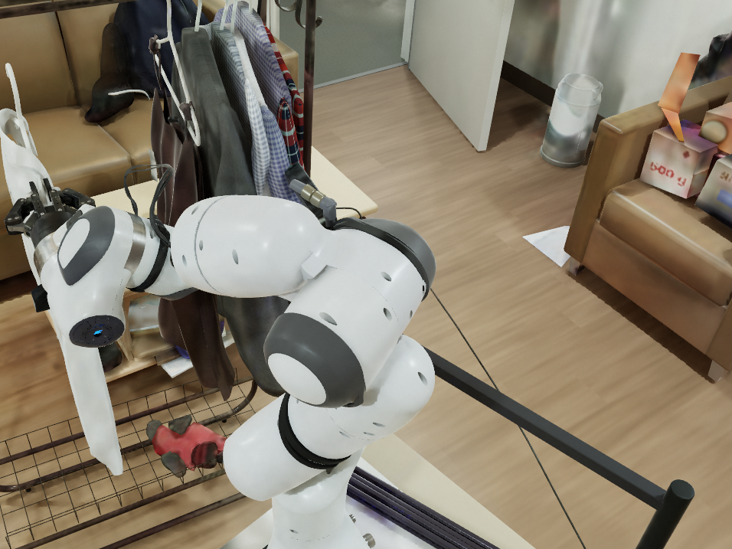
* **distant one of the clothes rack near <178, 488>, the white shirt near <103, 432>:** clothes rack
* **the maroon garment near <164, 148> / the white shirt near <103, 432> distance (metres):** 0.62
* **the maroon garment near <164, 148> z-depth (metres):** 1.68
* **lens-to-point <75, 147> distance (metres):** 2.81
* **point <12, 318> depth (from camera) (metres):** 2.78
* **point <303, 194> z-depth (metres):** 0.83
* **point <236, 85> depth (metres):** 1.47
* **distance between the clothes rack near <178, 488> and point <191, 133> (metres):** 1.07
